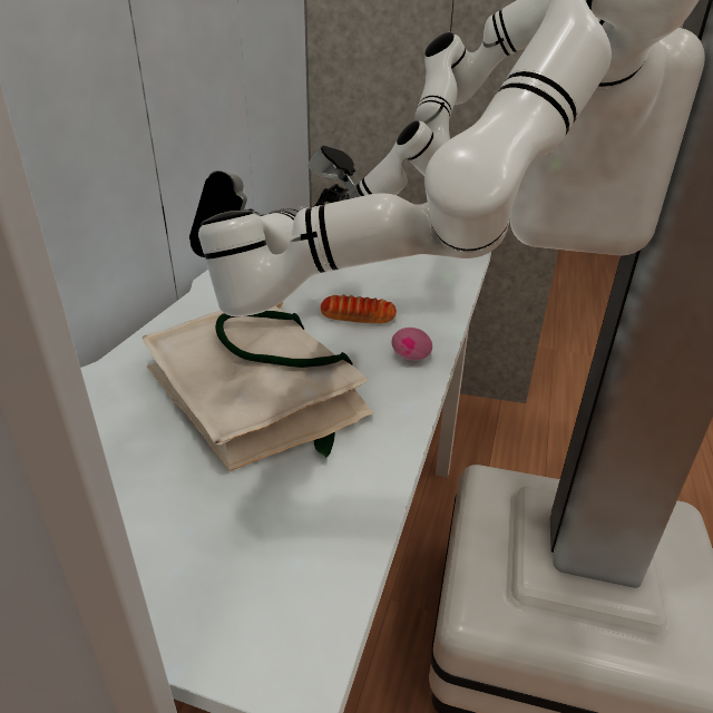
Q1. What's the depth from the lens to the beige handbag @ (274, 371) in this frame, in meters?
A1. 0.863 metres

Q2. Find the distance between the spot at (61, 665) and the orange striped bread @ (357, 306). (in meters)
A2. 0.761 metres

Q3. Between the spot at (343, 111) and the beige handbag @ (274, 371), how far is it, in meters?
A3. 1.089 metres

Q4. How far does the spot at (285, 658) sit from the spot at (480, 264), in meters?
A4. 1.025 metres

